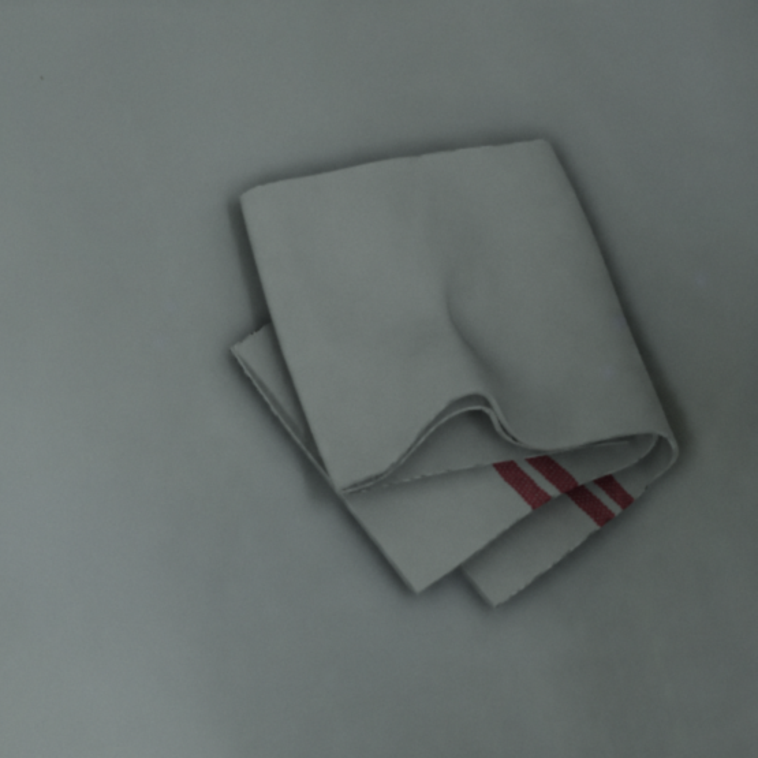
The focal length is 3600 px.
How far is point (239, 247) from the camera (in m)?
1.615
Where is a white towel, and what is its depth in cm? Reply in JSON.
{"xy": [467, 385], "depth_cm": 156.9}
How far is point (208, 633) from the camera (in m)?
1.572
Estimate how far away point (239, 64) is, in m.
1.635
